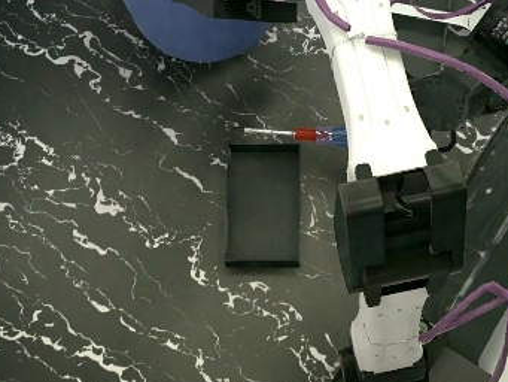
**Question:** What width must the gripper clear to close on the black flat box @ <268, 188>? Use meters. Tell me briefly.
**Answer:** Looks like 0.092 m.

